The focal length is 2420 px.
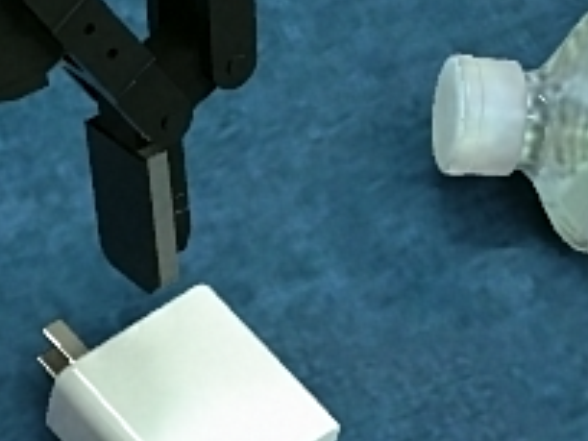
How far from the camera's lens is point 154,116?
1.678 ft

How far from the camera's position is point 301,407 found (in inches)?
22.86

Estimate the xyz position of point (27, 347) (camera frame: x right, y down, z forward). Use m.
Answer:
(-0.067, 0.032, 0.608)

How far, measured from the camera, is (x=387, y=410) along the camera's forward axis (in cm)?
61.8

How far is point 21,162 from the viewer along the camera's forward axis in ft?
2.106

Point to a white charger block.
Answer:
(136, 404)

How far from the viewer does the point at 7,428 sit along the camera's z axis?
0.593m

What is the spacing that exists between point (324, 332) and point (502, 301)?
0.168 ft

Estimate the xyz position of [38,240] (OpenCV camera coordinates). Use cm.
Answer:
(-6.6, 0.5, 62.8)

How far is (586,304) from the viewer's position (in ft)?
2.135

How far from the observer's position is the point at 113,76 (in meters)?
0.492

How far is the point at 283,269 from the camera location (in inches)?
25.12
